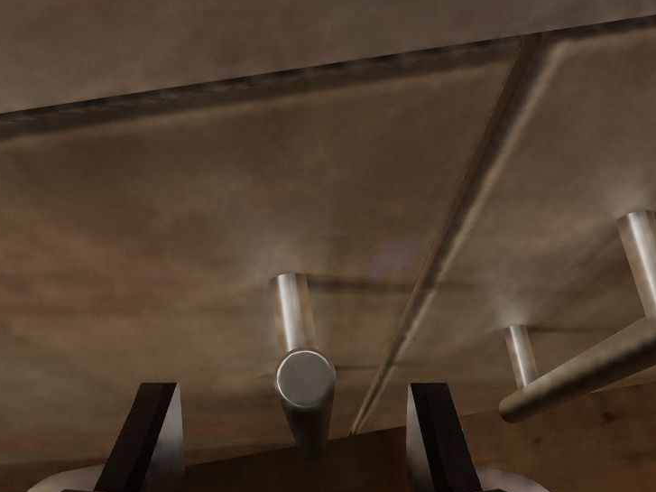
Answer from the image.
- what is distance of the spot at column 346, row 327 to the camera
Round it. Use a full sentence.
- Seen from the camera, the spot at column 346, row 327 lies at a depth of 0.25 m.
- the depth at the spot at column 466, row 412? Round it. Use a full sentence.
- In this image, the depth of the spot at column 466, row 412 is roughly 0.68 m.
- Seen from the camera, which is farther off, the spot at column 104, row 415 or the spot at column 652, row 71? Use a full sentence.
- Out of the spot at column 104, row 415 and the spot at column 652, row 71, the one further from the camera is the spot at column 104, row 415.
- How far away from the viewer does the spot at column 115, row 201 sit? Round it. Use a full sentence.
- The range from the camera to the spot at column 115, row 201 is 0.13 m.
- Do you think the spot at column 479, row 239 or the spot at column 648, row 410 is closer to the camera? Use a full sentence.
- Looking at the spot at column 479, row 239 and the spot at column 648, row 410, the camera sits closer to the spot at column 479, row 239.
